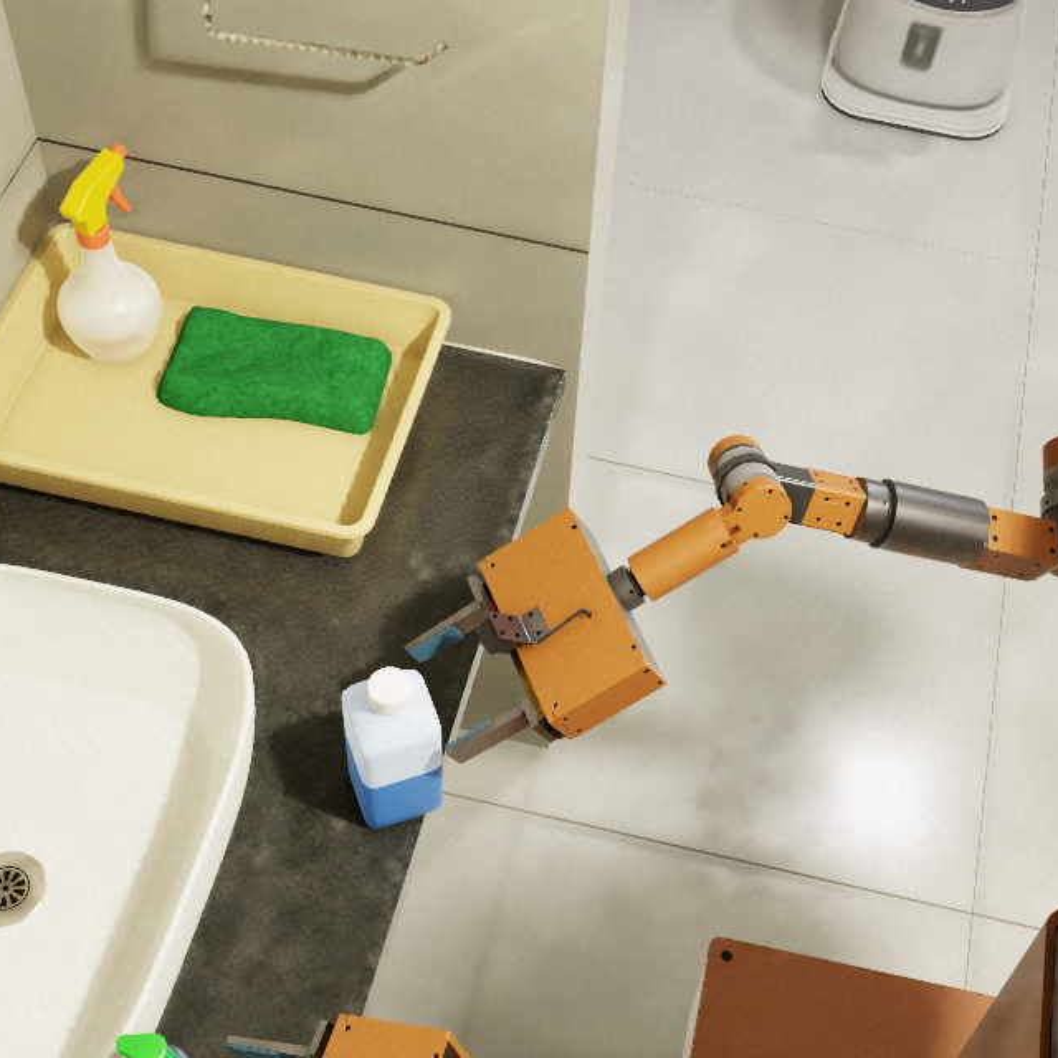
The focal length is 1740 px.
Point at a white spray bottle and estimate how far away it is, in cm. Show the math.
Location: (118, 316)
Opposite edges: (70, 274), (151, 342)
Size in the image = √((151 - 70)² + (342 - 274)²) = 106 px
Actual size ≈ 9.6 cm
Distance from the camera = focal length × actual size / size in the image = 1740 × 9.6 / 106 = 157.6 cm
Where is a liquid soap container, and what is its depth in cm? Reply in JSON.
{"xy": [397, 762], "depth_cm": 134.5}
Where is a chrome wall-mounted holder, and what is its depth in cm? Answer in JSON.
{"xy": [255, 38], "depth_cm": 142.0}
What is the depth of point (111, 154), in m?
1.58
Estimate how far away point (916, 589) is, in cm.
255.3
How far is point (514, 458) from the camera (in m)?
1.66
